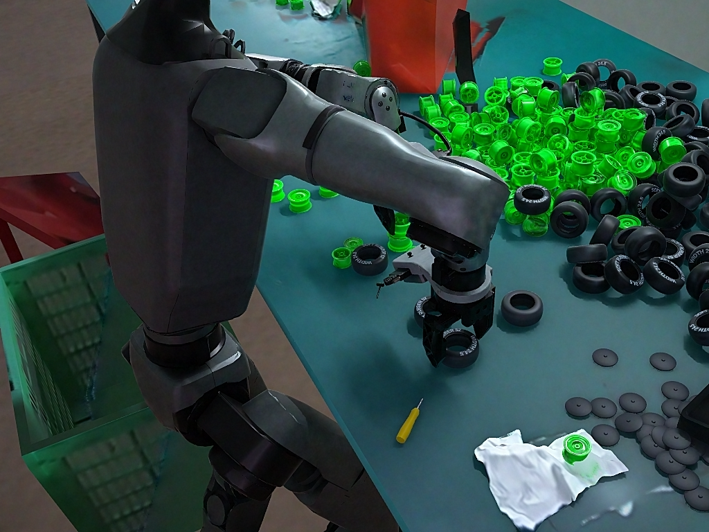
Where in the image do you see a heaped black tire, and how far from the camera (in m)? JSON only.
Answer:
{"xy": [579, 280], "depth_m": 0.971}

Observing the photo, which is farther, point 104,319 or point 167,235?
point 104,319

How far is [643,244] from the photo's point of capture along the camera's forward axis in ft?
3.152

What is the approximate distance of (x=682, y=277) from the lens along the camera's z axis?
95.5cm

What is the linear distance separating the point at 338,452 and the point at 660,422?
361mm

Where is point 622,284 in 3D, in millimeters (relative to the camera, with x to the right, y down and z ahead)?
(323, 22, 946)

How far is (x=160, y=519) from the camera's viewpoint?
4.944ft

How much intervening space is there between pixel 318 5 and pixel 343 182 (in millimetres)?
1251

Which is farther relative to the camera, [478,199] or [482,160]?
[482,160]

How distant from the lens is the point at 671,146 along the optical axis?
1.112 m

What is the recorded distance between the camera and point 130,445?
1339 millimetres

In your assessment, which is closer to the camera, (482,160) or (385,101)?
(385,101)

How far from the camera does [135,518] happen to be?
1.470 m

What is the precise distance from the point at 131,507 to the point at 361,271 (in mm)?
734

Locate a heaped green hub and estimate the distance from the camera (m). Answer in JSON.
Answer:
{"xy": [505, 155], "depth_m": 1.174}

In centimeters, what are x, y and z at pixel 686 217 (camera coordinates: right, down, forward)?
(43.4, -6.4, 102.6)

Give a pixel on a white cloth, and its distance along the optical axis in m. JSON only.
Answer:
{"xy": [513, 484], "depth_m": 0.767}

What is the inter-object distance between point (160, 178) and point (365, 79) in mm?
338

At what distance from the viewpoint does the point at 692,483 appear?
29.59 inches

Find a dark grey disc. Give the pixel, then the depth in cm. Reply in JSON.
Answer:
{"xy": [676, 455], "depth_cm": 77.4}

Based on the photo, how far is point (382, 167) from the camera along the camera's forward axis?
0.591 m
